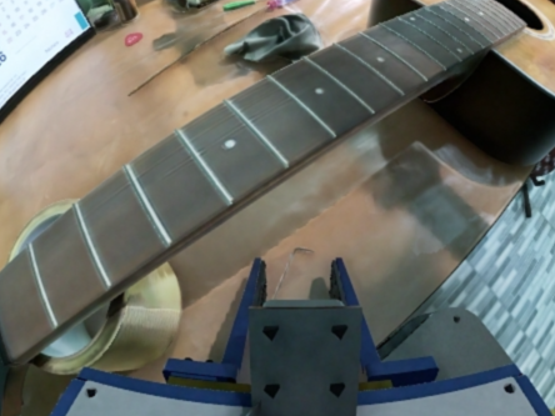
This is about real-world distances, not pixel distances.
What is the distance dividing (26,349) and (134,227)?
0.242 ft

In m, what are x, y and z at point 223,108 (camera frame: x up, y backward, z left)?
(0.045, -0.133, 0.025)

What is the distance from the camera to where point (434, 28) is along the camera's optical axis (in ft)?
0.523

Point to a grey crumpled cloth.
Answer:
(254, 46)

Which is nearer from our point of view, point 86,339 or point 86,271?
point 86,271

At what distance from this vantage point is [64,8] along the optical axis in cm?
28.3

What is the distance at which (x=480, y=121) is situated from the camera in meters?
0.210

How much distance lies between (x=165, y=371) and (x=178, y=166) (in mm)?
78

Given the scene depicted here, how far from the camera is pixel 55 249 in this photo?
108 mm

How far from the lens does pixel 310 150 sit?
122 mm

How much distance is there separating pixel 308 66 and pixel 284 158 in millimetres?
56

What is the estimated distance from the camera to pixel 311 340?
7.0cm

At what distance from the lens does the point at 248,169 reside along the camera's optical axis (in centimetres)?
11.9

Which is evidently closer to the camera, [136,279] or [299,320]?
[299,320]

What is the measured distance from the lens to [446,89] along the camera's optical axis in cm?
20.4

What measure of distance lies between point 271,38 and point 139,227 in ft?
0.765

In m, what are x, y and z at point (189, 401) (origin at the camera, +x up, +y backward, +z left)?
(-0.057, -0.078, 0.027)

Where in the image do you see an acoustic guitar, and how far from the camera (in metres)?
[504,93], 0.175 metres

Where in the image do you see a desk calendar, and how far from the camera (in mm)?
[8, 30], 238 mm

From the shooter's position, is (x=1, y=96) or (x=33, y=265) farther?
(x=1, y=96)
